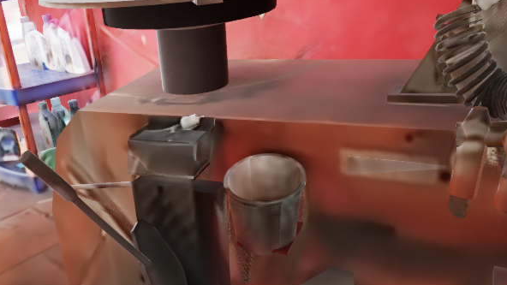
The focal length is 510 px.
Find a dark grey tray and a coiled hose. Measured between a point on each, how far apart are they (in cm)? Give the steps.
Dark grey tray: at (193, 152), depth ≈ 82.1 cm
Coiled hose: at (493, 88), depth ≈ 70.5 cm
Offset in the image plane ≈ 42.1 cm
Depth offset = 82.1 - 70.5 = 11.6 cm
Distance = √(offset in the image plane² + depth offset²) = √(42.1² + 11.6²) = 43.7 cm
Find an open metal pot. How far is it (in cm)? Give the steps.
Location: (253, 191)
Edge pixels: (265, 153), (265, 254)
Span in the image = 254 - 153 = 101 px
Actual span ≈ 16.5 cm
Distance = focal length · actual span / span in the image = 510 · 16.5 / 101 = 83.3 cm
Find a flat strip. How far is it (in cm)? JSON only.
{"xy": [372, 166], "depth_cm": 77.3}
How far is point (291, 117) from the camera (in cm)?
82.3
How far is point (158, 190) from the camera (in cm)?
88.2
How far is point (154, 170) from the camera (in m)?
0.875
